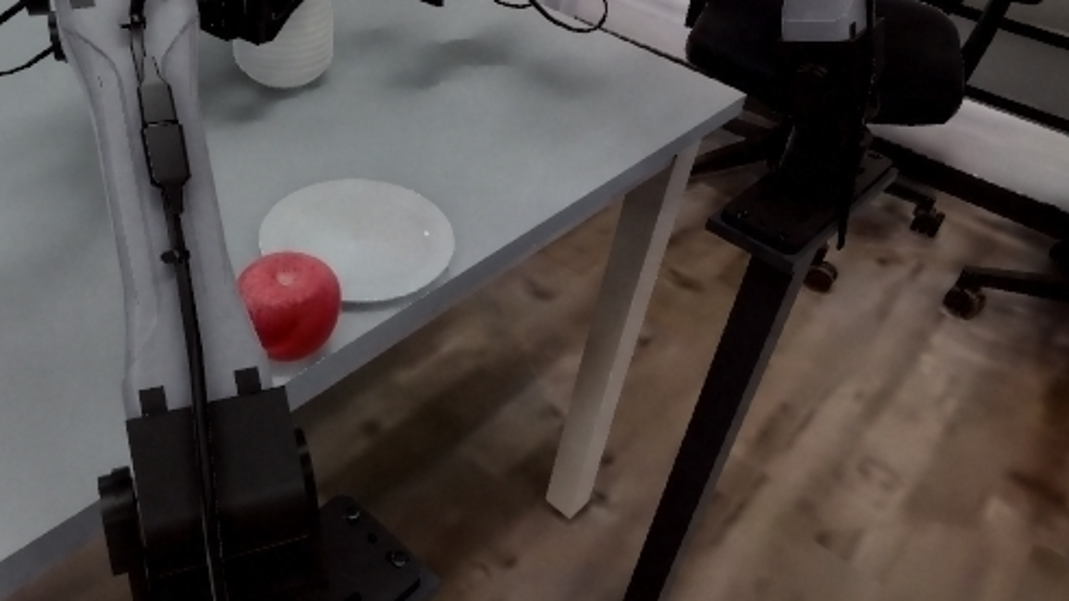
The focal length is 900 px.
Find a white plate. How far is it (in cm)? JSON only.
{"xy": [390, 227], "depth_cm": 74.4}
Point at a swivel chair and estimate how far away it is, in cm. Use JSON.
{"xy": [963, 297], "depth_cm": 181.8}
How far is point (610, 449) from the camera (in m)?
1.520
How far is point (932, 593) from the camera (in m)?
1.344
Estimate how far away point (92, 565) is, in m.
1.291
